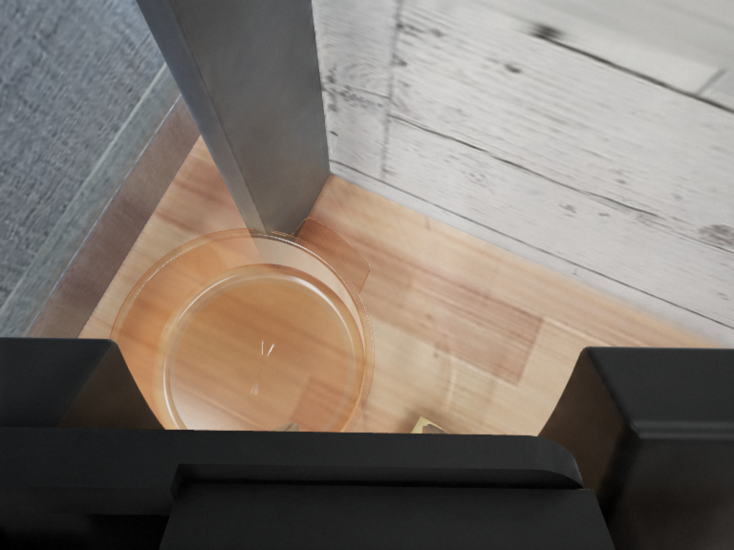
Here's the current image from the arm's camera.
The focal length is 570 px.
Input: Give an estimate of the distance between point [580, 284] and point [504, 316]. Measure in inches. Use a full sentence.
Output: Point [580, 284] and point [504, 316] are 1.4 in apart.
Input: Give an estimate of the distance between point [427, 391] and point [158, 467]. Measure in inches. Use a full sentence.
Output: Point [427, 391] and point [158, 467] are 7.4 in apart.
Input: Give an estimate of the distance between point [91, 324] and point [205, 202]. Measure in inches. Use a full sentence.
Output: Point [91, 324] and point [205, 202] are 2.6 in apart.
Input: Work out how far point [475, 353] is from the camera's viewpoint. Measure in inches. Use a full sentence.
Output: The scene depth at point [475, 353] is 8.8 in.
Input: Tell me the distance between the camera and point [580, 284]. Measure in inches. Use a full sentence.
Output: The distance from the camera to point [580, 284] is 9.1 in.
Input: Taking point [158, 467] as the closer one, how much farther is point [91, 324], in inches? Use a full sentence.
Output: The range offset of point [91, 324] beyond point [158, 467] is 7.3 in.
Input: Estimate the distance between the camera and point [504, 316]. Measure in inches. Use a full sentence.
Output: The distance from the camera to point [504, 316] is 8.9 in.
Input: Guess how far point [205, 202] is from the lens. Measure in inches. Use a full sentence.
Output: The photo places point [205, 202] at a depth of 9.4 in.
